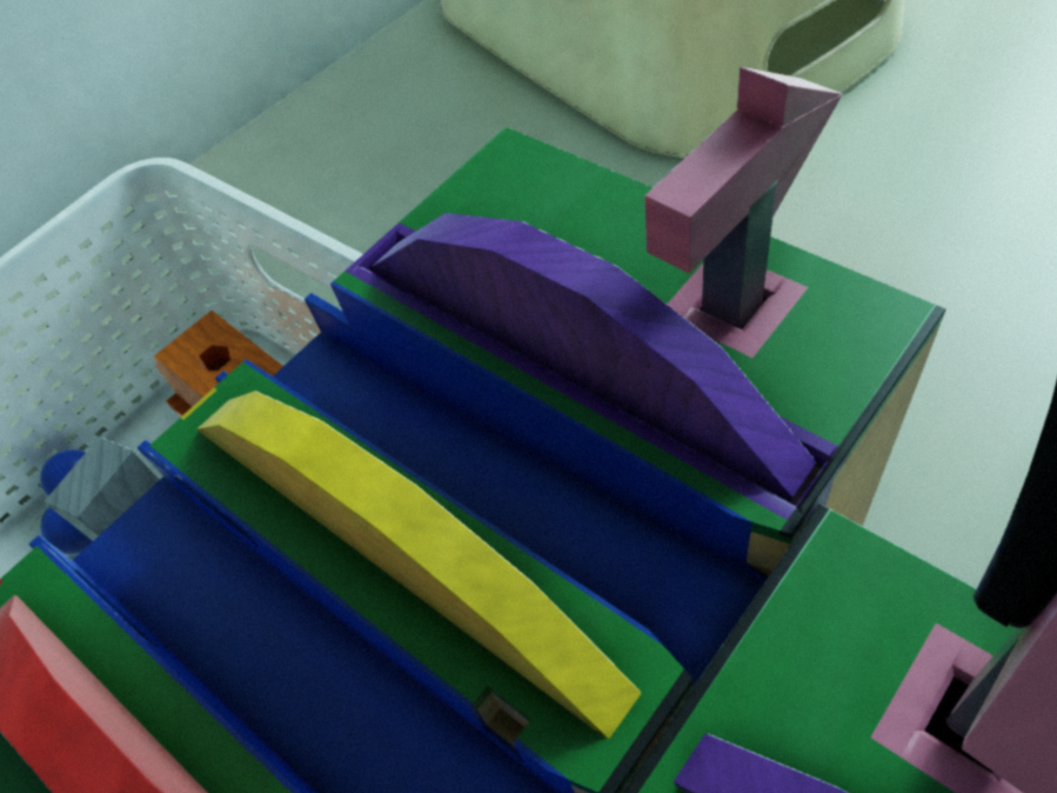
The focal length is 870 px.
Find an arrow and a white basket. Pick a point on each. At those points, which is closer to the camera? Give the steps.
Arrow: pixel (735, 234), depth ≈ 17.3 cm
White basket: pixel (84, 211), depth ≈ 31.3 cm
Comparison: 17.3 < 31.3
Closer: arrow
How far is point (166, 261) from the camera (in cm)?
34.8
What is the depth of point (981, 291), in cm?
35.4
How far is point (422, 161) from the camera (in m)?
0.44
